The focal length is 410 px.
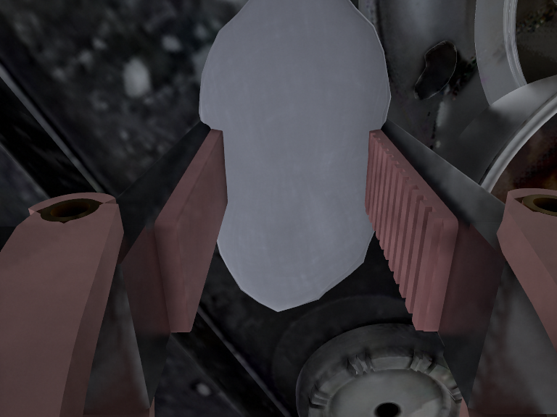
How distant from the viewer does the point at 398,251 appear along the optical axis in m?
0.073

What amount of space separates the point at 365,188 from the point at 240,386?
11.1 centimetres

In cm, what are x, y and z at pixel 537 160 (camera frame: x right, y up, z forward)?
(12.2, 2.3, 19.5)

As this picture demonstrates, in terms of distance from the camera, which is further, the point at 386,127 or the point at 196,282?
the point at 386,127

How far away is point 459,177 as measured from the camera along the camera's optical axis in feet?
0.220

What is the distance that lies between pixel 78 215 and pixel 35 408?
0.026 meters

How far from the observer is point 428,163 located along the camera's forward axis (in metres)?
0.073

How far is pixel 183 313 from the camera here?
0.203 ft

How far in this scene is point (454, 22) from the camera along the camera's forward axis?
0.838 feet

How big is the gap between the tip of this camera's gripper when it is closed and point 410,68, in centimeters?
19.3

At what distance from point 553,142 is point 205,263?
186 mm

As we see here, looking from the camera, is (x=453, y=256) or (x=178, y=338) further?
(x=178, y=338)

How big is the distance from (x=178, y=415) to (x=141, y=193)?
0.433 feet

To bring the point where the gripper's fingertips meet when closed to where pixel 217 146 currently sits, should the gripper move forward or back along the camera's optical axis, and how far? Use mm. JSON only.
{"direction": "back", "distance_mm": 18}

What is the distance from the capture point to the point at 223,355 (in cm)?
17.1

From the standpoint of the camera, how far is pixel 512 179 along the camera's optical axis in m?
0.200

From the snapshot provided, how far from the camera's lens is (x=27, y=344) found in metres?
0.027

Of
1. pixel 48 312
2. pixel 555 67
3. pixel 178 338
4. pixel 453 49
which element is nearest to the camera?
pixel 48 312

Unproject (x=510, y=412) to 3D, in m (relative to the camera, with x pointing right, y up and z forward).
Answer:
(0.029, -0.026, 0.052)

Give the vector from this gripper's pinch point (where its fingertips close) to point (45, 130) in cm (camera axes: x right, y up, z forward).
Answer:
(-8.2, 1.3, 2.8)

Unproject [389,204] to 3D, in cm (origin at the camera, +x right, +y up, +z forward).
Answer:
(2.1, 0.1, 7.9)

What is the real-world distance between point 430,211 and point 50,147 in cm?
12.5

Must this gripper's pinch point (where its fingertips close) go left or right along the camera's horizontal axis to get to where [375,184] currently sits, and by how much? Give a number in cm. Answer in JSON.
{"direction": "right", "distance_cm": 1.8}

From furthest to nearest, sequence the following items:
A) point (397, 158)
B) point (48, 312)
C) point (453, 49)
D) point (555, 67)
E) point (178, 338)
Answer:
point (453, 49) → point (555, 67) → point (178, 338) → point (397, 158) → point (48, 312)

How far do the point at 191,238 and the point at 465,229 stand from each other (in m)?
0.039

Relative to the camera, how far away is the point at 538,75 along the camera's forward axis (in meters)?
0.237
